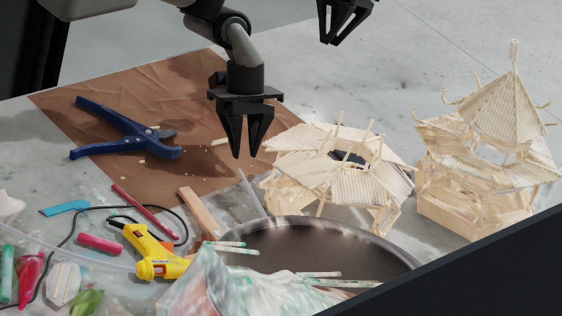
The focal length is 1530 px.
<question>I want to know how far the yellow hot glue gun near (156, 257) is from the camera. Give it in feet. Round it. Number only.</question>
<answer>7</answer>
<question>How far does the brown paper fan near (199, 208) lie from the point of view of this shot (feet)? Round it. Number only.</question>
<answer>7</answer>
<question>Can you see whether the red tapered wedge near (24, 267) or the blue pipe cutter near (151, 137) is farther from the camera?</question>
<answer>blue pipe cutter</answer>
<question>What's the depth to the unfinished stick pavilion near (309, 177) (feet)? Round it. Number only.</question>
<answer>7</answer>
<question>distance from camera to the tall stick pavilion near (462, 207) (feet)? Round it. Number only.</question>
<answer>8</answer>
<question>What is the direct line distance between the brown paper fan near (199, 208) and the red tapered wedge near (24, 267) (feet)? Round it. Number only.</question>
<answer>1</answer>
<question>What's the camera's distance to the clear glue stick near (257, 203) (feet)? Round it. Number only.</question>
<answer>7</answer>
